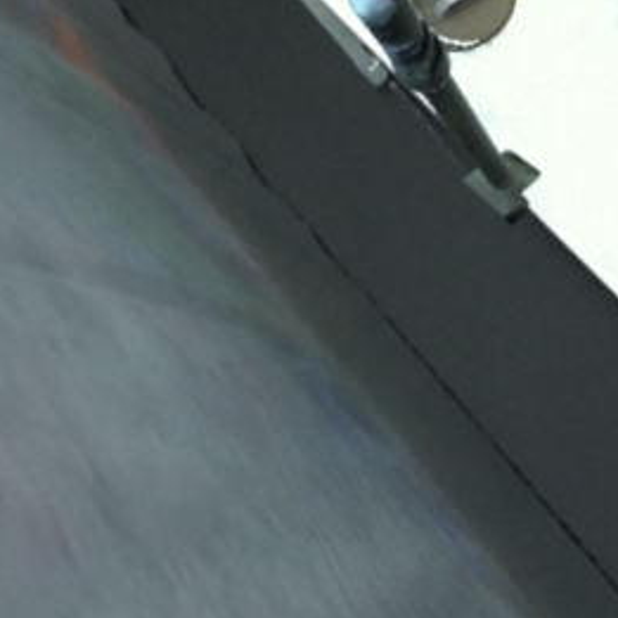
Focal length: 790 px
Pick the farther one: point (432, 415) or point (351, 543).
=> point (432, 415)
2ft: is point (477, 339) farther than that from the camera?
=> Yes
What is the distance between the camera and point (235, 477)? Report lengths in feet.
=> 1.9
depth of point (380, 249)
Report lengths in feet.
=> 5.2
